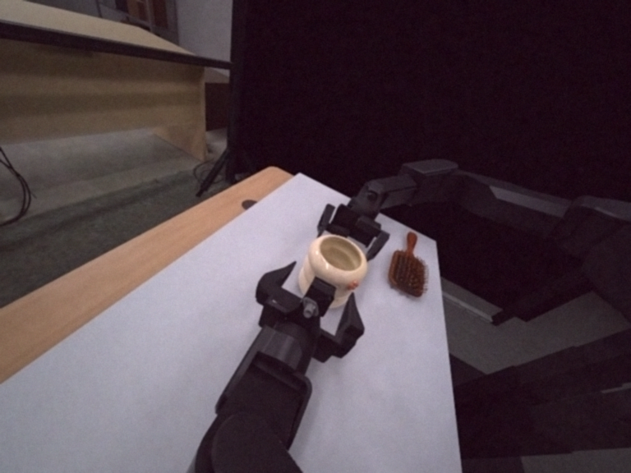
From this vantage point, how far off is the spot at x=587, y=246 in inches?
Somewhere near 17.3 inches.
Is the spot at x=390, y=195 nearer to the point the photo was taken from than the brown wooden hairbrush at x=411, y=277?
no
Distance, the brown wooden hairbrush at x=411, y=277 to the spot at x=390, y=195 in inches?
approx 8.5 inches
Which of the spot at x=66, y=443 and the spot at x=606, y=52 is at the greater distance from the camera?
Probably the spot at x=606, y=52.
